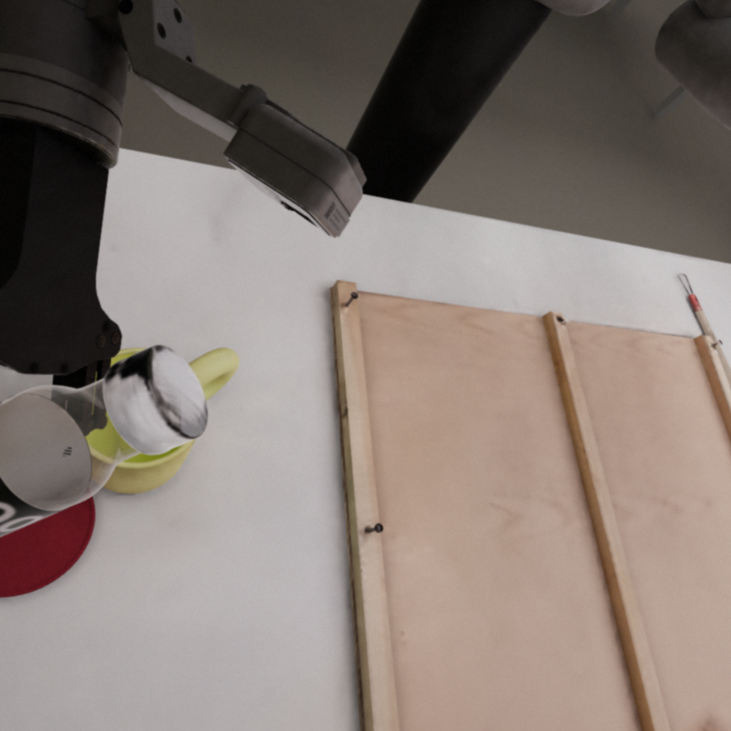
- Say the depth of point [704, 602].
- 0.567 m.
- Identify whichever of point [515, 366] and point [90, 51] lies farther from the camera.
- Point [515, 366].
- distance from point [515, 366] to point [434, 119]?
- 0.318 m.
- which one closer to camera, point [426, 34] or point [74, 262]?
- Point [74, 262].
- How far into the scene is point [196, 426], counting from the camera?
- 0.215 m.
- How far is point [434, 119] from me, looking through this camera?
- 0.644 m.
